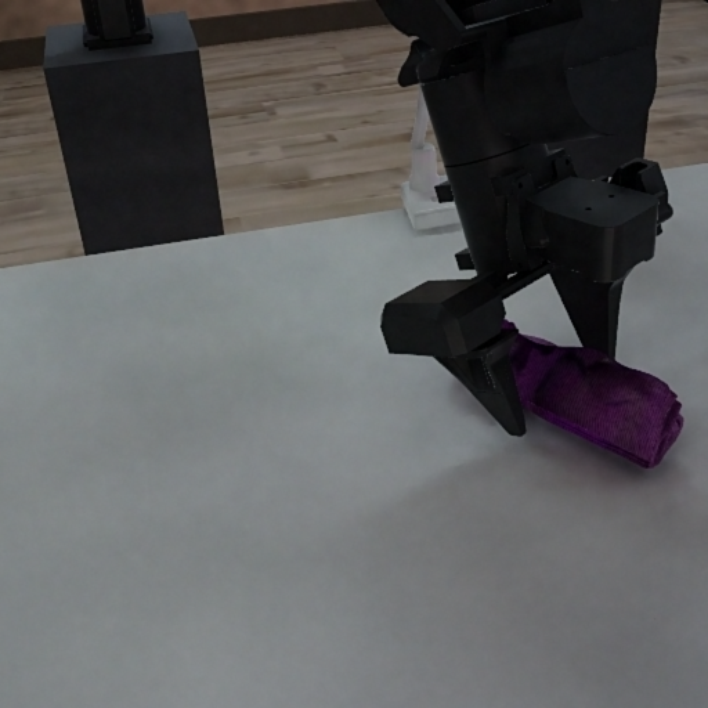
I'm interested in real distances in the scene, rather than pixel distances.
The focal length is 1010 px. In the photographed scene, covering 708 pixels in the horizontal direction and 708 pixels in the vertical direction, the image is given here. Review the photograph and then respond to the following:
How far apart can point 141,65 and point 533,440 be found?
0.55 meters

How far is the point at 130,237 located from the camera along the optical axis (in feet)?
3.32

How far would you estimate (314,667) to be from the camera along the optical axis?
0.46 m

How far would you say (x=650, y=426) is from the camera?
21.36 inches

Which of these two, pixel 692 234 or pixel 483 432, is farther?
pixel 692 234

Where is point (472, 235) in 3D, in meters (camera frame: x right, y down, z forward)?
(0.066, -0.066, 0.561)

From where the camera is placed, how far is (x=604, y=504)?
0.54 m

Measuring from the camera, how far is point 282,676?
458 mm

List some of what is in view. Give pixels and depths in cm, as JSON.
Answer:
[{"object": "purple cloth", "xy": [613, 400], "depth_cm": 55.8}]

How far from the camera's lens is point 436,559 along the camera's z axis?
0.51 metres

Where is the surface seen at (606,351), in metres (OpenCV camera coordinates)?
(0.154, -0.001, 0.617)

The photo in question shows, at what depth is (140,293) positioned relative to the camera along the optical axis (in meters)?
0.76

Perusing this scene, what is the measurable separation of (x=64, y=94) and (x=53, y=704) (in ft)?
2.05

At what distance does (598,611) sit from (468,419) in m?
0.16

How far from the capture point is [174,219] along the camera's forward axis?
1.01 m

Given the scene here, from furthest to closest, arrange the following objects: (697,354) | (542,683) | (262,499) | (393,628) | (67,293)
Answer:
(67,293) > (697,354) > (262,499) > (393,628) > (542,683)

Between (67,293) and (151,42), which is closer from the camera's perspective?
(67,293)

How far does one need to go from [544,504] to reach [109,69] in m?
0.60
